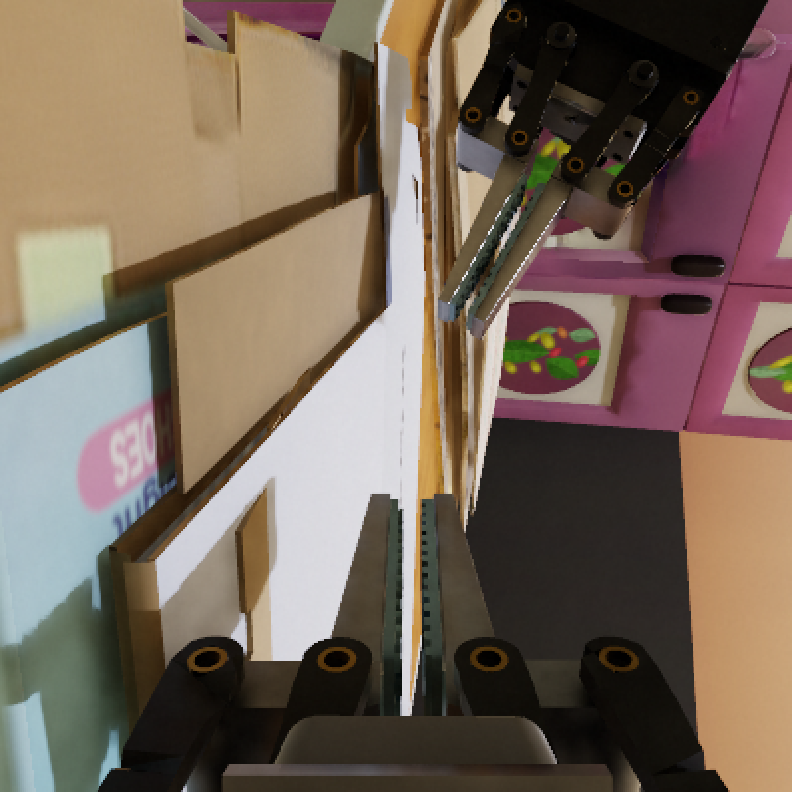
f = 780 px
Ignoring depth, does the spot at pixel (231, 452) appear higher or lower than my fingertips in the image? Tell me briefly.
In the image, the spot at pixel (231, 452) appears higher than the fingertips.
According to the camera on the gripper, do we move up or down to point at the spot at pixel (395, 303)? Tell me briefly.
Move the hand up.
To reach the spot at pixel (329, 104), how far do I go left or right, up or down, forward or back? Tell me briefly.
You'd move 30 millimeters left, 102 millimeters up and 136 millimeters forward.
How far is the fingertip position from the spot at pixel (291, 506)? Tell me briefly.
roughly 38 millimeters
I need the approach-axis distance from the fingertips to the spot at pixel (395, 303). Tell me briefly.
166 millimeters forward.
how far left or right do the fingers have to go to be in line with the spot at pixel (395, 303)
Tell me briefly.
Just about 7 millimeters left.
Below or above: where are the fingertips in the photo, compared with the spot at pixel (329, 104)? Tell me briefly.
The fingertips appear below the spot at pixel (329, 104) in the photo.
